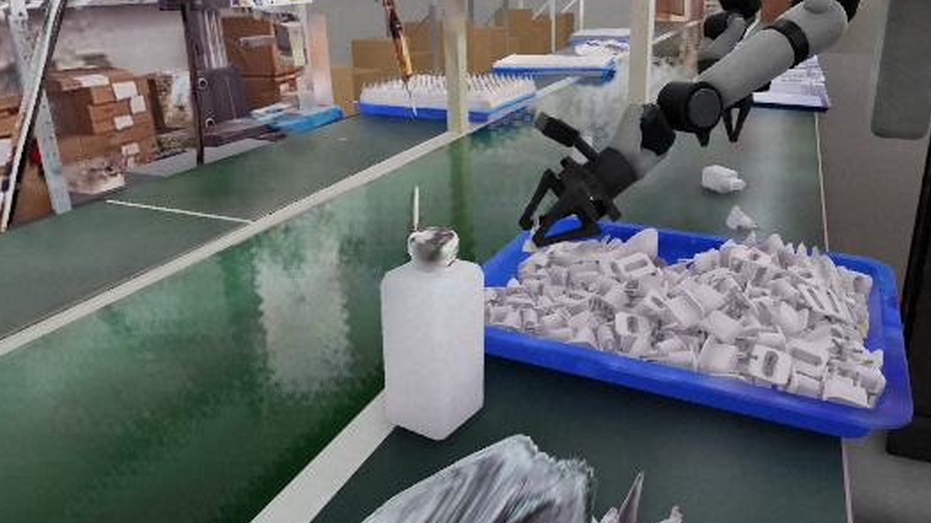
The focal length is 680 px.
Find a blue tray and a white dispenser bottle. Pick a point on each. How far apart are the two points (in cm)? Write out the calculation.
Blue tray: at (899, 415), depth: about 52.5 cm
White dispenser bottle: at (447, 360), depth: about 53.9 cm
Difference across the image: about 35.4 cm
Depth difference = 53.9 - 52.5 = 1.4 cm
Straight-line distance = sqrt(difference across the image^2 + depth difference^2) = sqrt(35.4^2 + 1.4^2) = 35.4 cm
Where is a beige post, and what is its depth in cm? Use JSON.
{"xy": [637, 70], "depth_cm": 144.1}
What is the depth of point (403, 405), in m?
0.563
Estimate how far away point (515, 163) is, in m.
1.391
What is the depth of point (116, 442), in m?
0.568
